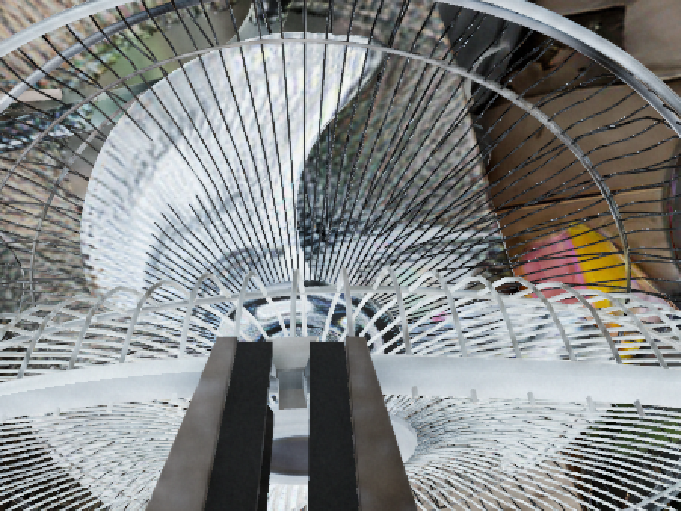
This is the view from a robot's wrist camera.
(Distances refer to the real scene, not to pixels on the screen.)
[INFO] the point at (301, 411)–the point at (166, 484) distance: 26.3 centimetres
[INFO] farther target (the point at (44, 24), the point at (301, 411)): the point at (301, 411)
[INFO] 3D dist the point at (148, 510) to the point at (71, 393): 8.0 centimetres
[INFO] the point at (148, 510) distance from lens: 12.3 centimetres
